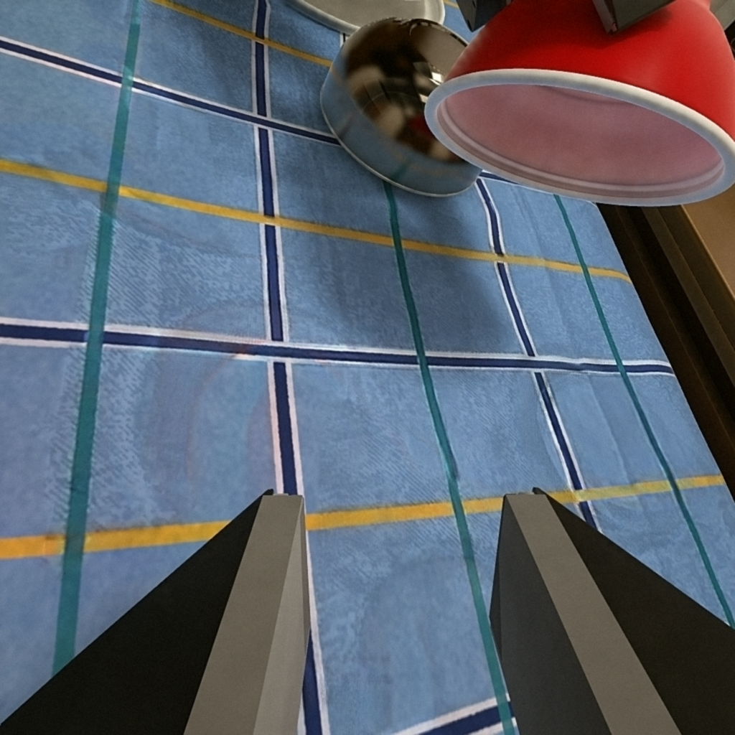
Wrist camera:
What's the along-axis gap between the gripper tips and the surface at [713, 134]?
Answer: 9.7 centimeters
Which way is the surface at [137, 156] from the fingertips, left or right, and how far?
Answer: left by 12.2 centimeters
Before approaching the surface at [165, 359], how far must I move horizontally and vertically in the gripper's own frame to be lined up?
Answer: left by 9.0 centimeters, down by 1.1 centimeters
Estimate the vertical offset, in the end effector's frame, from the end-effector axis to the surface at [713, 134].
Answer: up by 7.1 centimeters
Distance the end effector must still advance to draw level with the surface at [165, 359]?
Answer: 13.0 centimeters
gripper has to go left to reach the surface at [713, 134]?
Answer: nope
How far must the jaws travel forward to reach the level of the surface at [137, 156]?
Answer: 20.8 centimeters
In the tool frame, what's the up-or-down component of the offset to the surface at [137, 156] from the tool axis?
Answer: up by 7.0 centimeters
